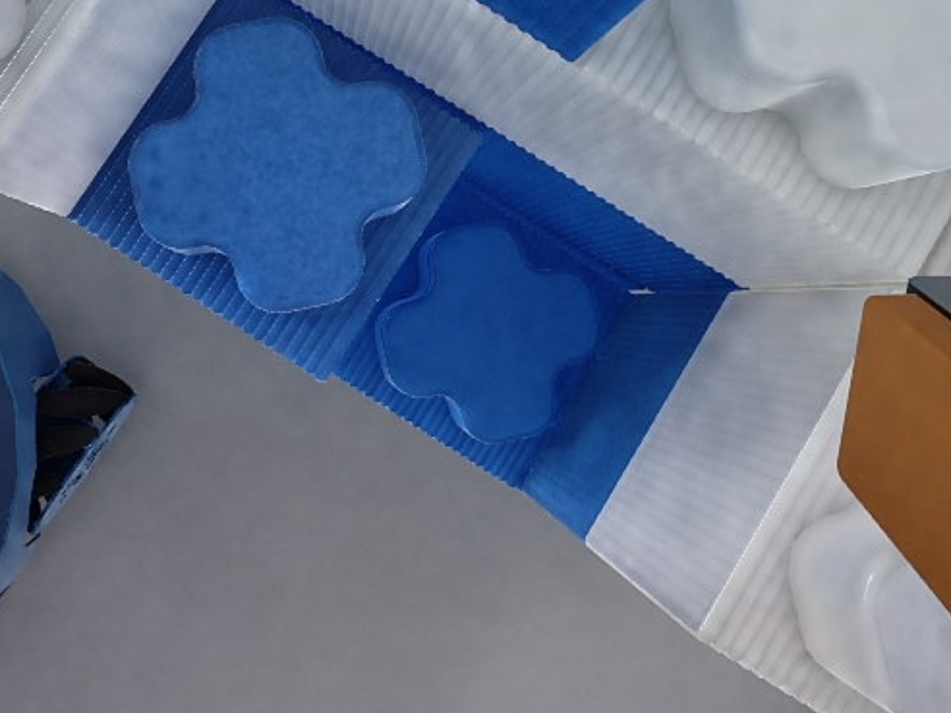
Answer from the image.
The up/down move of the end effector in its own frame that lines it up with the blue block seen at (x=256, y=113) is 0.072 metres down.
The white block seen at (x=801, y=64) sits 0.305 metres from the gripper's fingertips.
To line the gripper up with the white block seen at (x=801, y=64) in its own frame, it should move 0.147 metres to the right and 0.026 metres down.
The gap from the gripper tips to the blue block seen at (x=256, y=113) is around 0.409 metres.
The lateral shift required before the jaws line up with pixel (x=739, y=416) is 0.167 metres to the right.
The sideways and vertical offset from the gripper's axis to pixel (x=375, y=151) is 0.013 metres to the right and 0.089 metres down.
